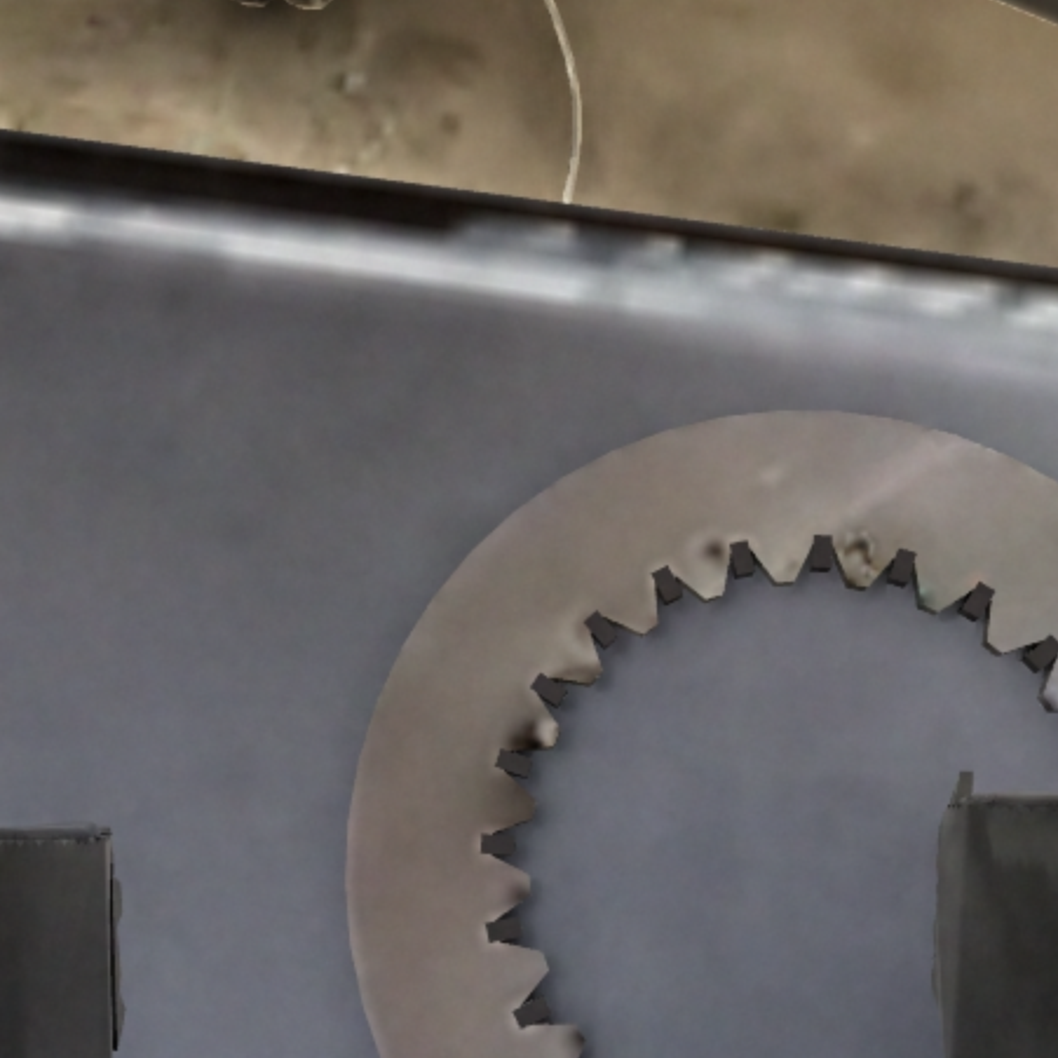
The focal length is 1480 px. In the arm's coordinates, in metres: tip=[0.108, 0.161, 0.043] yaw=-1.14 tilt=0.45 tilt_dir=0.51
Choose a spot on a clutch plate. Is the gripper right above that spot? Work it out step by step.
Clutch plate: pixel (993, 543)
Where the gripper would land: (533, 928)
Gap right in the image: about 0.049 m
Gap up in the image: about 0.039 m
Image right, in the arm's axes = (cos(yaw), sin(yaw)) = (cos(-1.14), sin(-1.14)) = (0.418, -0.909)
Image up, in the arm's axes = (-sin(yaw), cos(yaw)) = (0.909, 0.418)
Move = gap right * image right + gap up * image up = 0.049 * (0.418, -0.909) + 0.039 * (0.909, 0.418) = (0.056, -0.028) m
New position = tip + move = (0.108, 0.161) + (0.056, -0.028) = (0.164, 0.133) m
Distance to move = sqrt(0.056^2 + (-0.028)^2) = 0.063 m
Lined up (within 0.02 m)? 0.063 >= 0.02, so no
